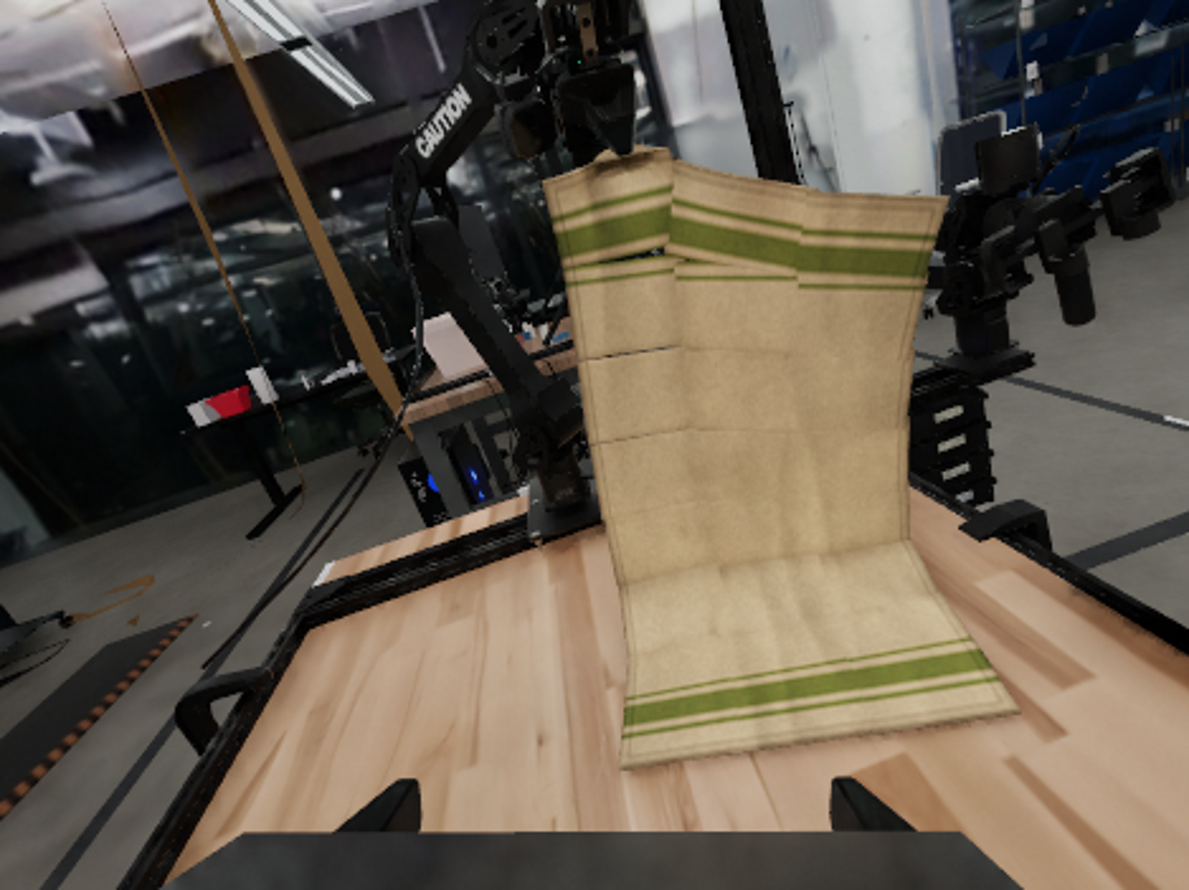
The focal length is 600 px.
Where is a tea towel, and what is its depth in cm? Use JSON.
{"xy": [782, 353], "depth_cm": 46.4}
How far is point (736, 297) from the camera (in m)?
0.453
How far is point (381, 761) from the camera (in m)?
0.500
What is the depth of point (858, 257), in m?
0.419
